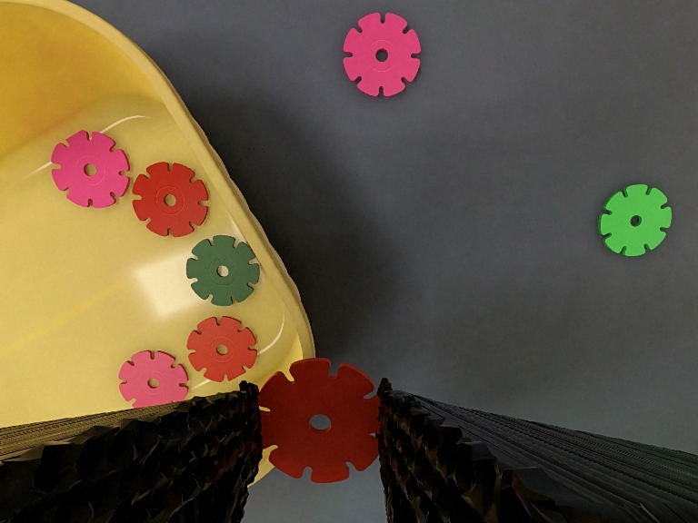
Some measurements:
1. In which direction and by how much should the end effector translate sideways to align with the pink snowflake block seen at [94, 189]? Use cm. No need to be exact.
11 centimetres to the left
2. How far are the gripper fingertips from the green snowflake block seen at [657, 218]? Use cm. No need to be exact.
About 18 centimetres
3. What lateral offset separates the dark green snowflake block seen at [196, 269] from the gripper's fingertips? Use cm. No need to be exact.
6 centimetres to the left
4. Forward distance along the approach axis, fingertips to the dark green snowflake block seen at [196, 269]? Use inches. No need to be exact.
About 3 inches
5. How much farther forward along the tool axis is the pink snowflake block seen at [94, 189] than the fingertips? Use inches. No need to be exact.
About 3 inches
